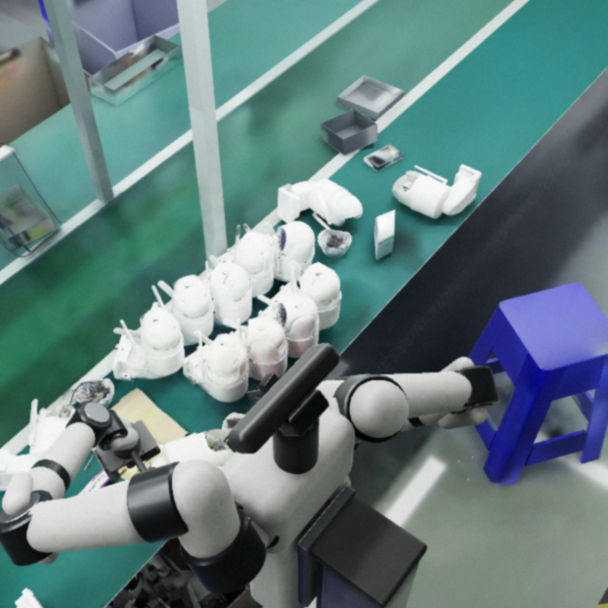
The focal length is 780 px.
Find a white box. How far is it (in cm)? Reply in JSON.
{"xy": [381, 241], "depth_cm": 199.5}
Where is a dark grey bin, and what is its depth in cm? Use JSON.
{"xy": [351, 139], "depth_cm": 227.9}
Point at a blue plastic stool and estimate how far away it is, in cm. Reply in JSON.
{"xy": [557, 332], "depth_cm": 215.5}
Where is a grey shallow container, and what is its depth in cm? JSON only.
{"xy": [369, 102], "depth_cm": 248.9}
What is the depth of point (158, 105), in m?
2.543
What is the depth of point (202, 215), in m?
1.920
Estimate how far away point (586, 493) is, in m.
2.415
